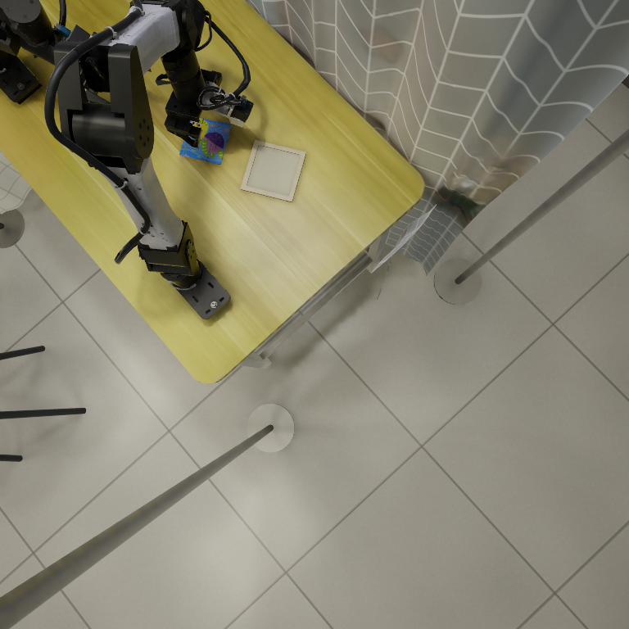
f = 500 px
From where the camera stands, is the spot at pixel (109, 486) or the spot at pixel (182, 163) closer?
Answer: the spot at pixel (182, 163)
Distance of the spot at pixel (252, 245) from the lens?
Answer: about 99.0 centimeters
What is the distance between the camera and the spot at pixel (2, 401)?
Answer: about 173.4 centimeters
